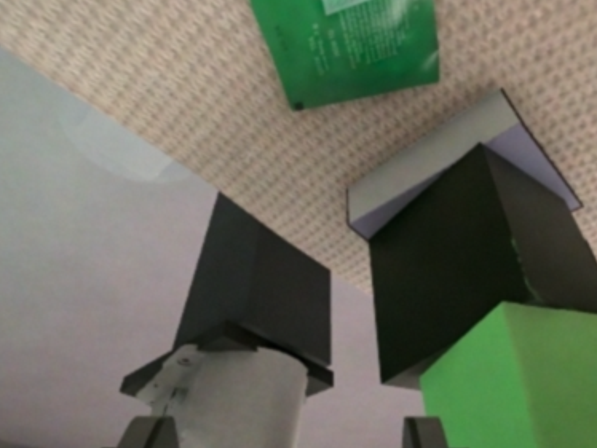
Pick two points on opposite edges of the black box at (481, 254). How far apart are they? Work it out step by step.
Physical size: about 12.9 cm
Endpoints: (373, 293), (576, 221)
Apparent size = sqrt((576 - 373)^2 + (293 - 221)^2) = 215 px
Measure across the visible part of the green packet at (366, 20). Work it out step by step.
Physical size: about 9.5 cm
Endpoints: (268, 46), (433, 3)
Apparent size = sqrt((433 - 268)^2 + (46 - 3)^2) = 171 px
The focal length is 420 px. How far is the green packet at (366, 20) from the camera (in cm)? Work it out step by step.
Depth = focal length * physical size / apparent size = 420 * 9.5 / 171 = 23.3 cm
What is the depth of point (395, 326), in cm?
23.3
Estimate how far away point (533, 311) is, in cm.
17.1
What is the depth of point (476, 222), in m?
0.21
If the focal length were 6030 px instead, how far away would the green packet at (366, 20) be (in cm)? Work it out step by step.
Depth = focal length * physical size / apparent size = 6030 * 9.5 / 171 = 335.0 cm
